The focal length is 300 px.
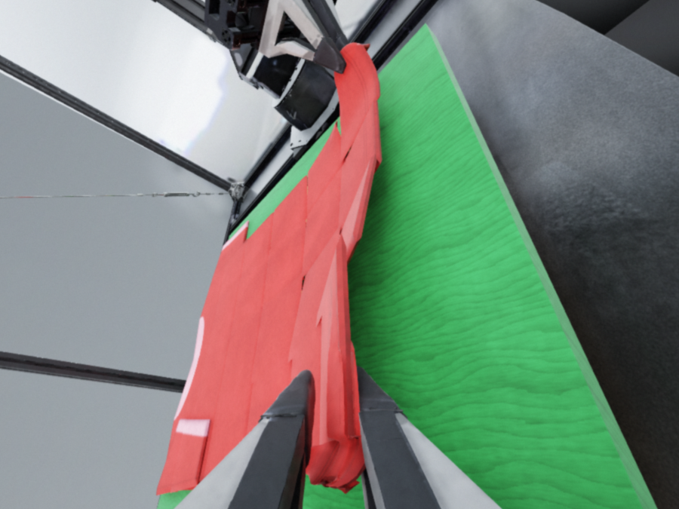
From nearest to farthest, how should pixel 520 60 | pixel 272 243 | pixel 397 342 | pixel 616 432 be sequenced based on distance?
pixel 616 432 → pixel 397 342 → pixel 520 60 → pixel 272 243

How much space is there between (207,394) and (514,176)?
392 mm

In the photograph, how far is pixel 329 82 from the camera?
0.560 metres

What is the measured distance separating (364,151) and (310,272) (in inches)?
4.44

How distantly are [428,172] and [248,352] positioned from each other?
0.248 metres

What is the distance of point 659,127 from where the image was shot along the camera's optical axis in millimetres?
186

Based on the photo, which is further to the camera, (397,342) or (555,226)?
(555,226)

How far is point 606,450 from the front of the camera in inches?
3.94

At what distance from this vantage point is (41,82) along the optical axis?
2.152 feet

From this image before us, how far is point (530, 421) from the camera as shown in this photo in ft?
0.386

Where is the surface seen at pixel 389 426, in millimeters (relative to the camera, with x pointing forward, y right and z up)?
(77, 13, -44)

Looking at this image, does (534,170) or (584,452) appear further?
(534,170)

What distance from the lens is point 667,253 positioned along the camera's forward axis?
16.1 cm

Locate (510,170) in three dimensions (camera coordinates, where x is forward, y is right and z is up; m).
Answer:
(0.251, 0.140, 0.069)

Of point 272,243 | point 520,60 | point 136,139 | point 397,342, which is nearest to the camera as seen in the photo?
point 397,342

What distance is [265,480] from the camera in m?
0.060

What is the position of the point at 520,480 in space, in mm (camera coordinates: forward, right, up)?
(113, 67, -84)

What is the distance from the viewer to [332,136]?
1.107 ft

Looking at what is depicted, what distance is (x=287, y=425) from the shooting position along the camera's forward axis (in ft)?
0.258

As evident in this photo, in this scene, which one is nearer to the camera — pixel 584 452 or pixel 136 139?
pixel 584 452

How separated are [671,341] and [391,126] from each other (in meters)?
0.236

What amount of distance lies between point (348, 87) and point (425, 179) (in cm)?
14.5

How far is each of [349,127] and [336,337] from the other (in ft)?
0.783
